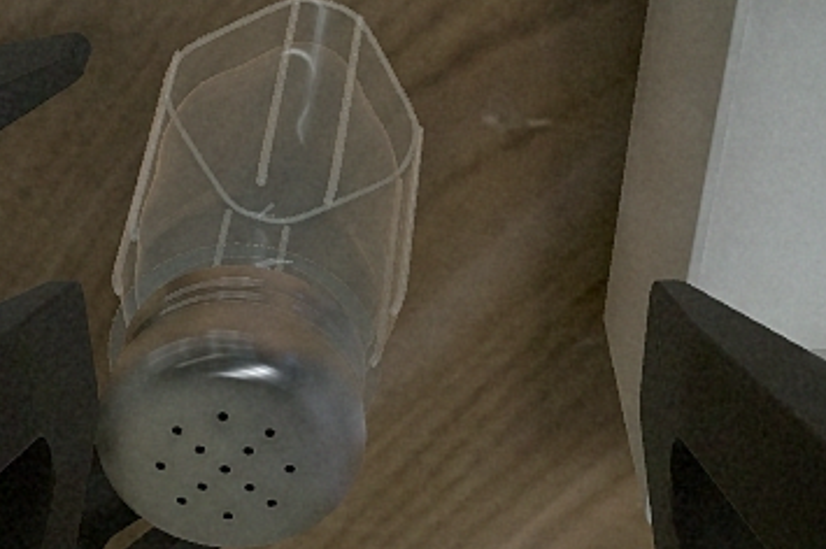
Question: how much left or right till im lined up with the salt shaker at column 271, row 157
[mm]
Answer: Left by 17 mm.

Question: How far ahead, along the approach direction, is the salt shaker at column 271, row 157 from the gripper fingers? [mm]
Answer: ~75 mm.

Question: I'm aiming for point column 212, row 354: left or right from here?
Answer: Left.

Question: Along the approach vector, what's the offset from the TCP to point column 212, row 354? [mm]
Answer: ~35 mm.

